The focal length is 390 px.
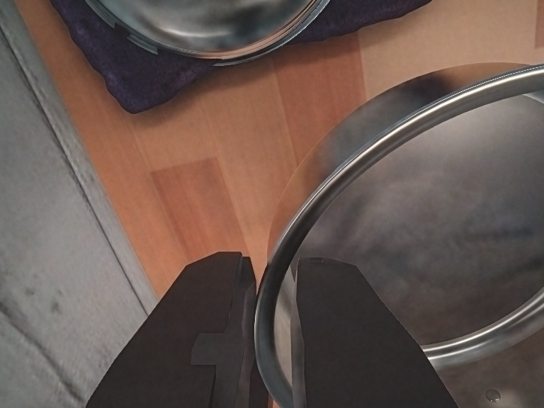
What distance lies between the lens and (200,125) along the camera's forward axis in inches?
5.72

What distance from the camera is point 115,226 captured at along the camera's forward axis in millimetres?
160

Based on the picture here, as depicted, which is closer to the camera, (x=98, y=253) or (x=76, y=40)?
(x=76, y=40)

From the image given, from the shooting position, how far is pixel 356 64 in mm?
135

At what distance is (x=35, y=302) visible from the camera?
0.356ft

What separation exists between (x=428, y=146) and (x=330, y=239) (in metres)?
0.032

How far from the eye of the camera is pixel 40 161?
0.399 ft

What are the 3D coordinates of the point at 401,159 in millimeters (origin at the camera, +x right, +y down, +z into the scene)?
(29, -10, 88)

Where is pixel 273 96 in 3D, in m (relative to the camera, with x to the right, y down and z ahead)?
(0.001, -0.039, 0.140)

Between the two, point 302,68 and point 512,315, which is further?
point 302,68

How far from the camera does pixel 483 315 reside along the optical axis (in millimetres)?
113

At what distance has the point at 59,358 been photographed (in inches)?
4.47

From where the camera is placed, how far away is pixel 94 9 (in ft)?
0.383

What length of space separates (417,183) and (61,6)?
11.5 centimetres

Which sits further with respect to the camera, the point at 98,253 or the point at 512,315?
the point at 98,253

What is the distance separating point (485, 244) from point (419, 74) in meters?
0.067

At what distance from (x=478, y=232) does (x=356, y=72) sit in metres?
0.069
